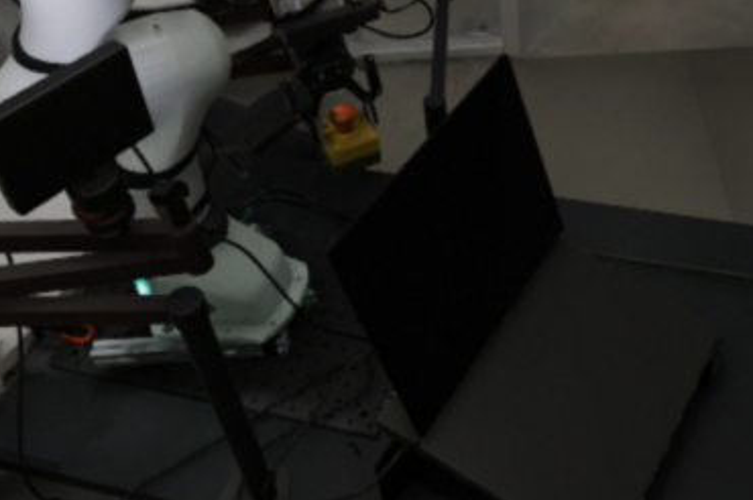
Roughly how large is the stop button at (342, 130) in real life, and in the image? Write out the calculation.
True span ≈ 9.8 cm
Endpoints: (331, 108), (362, 168)
Span in the image = √((362 − 331)² + (168 − 108)²) = 68 px
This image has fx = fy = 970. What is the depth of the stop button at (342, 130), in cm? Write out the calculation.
Depth = focal length × true span ÷ span in the image = 970 × 9.8 ÷ 68 = 139.8 cm
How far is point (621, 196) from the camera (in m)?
2.561
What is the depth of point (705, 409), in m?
1.172
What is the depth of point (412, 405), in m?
0.996
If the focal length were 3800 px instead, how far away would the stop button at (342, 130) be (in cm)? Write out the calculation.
Depth = focal length × true span ÷ span in the image = 3800 × 9.8 ÷ 68 = 547.6 cm
